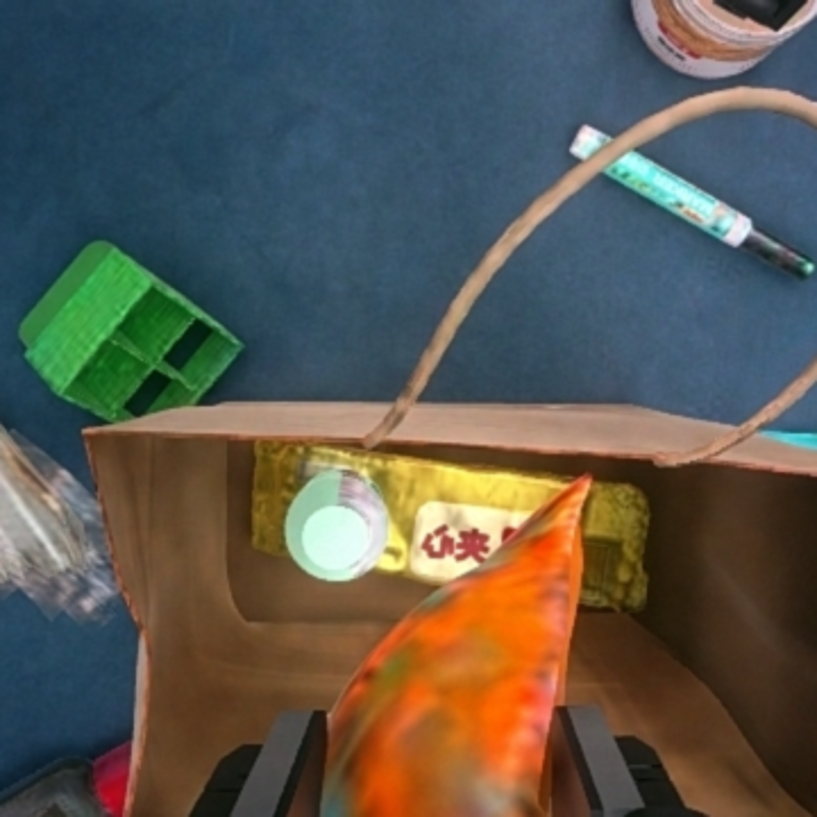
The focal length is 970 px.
Q1. Is the green container at x=78, y=350 at a distance of less than 600 millimetres from the tips of the gripper fingers?
A) Yes
B) No
A1. A) Yes

Q2. Need depth of the white straws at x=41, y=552 from the camera.
A) 432 millimetres
B) 862 millimetres
C) 3429 millimetres
D) 1719 millimetres
A2. A) 432 millimetres

Q3. How far apart sideways are the gripper tips and the mint-green bottle at x=307, y=498, and in what direction?
A) left 48 millimetres
B) right 48 millimetres
A3. A) left 48 millimetres

Q4. If you want to line up with the white straws, is it a left or a right move?
A) right
B) left
A4. B) left

